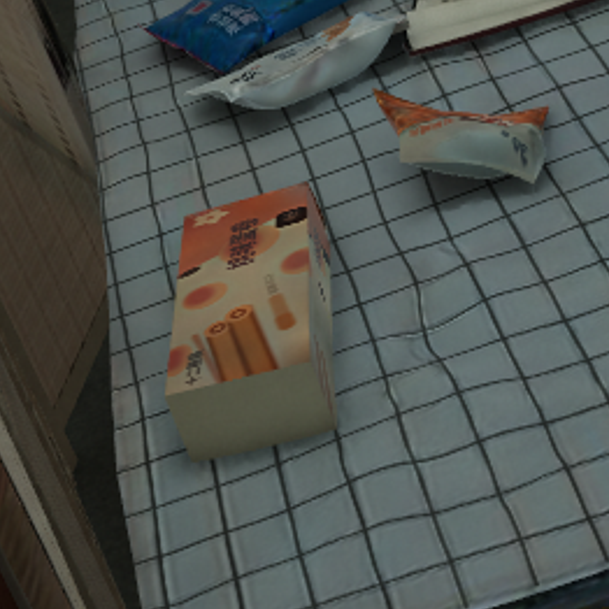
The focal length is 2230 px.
Q: Is the white snack bag at <331, 54> or the orange snack box at <273, 240> the nearer one?
A: orange snack box
Q: Please work out how wide the orange snack box at <273, 240> is. I need it in m. Round it.
A: 0.1
Q: Give an estimate of the distance between the white snack bag at <331, 54> and the orange snack box at <273, 240>. I need it in m. Round it.
A: 0.3
